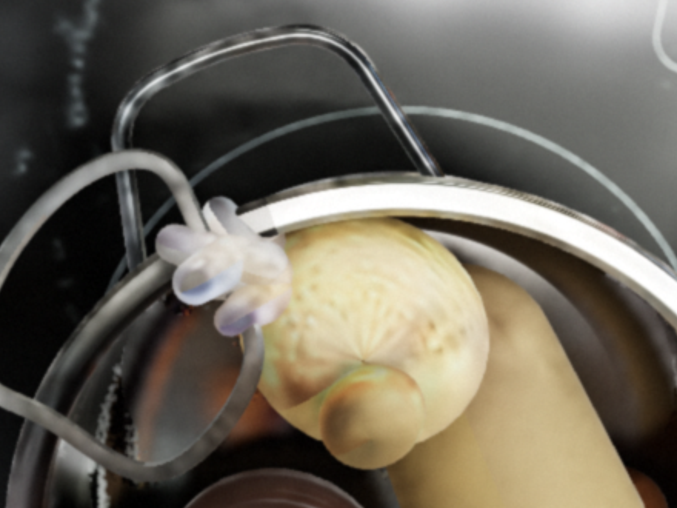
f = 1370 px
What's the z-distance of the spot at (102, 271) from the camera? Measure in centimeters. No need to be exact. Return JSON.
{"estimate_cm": 19}
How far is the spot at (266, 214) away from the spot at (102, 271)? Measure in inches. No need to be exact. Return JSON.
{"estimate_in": 2}
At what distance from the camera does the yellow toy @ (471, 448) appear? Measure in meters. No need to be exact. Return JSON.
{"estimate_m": 0.17}
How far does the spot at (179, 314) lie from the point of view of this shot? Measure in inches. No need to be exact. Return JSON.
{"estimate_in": 8}
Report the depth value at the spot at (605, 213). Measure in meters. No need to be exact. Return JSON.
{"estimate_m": 0.19}
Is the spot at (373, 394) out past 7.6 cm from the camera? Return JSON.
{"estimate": true}
